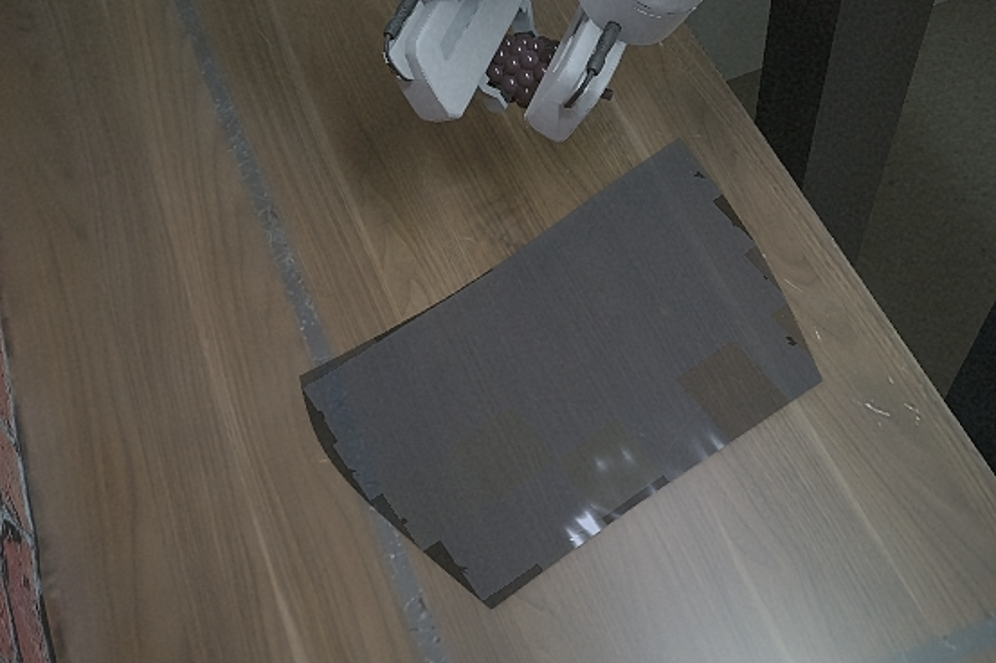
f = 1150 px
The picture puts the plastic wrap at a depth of 979 mm.
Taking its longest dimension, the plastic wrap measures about 413 mm.
